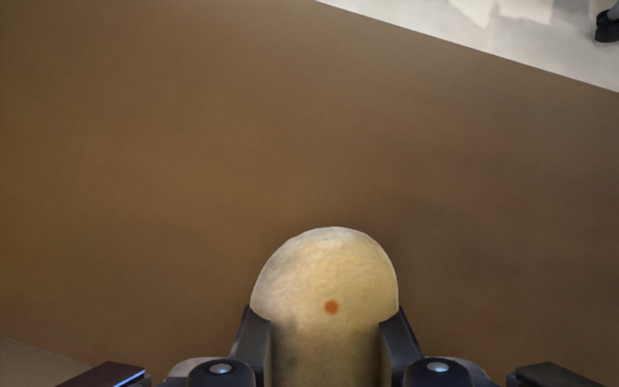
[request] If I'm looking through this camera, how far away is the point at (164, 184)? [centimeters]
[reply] 20.4 cm.
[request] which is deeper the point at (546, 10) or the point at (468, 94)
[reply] The point at (546, 10).
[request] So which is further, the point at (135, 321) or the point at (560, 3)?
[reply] The point at (560, 3).
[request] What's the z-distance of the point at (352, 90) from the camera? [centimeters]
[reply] 21.4 cm.
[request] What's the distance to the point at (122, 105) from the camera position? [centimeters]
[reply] 21.0 cm.
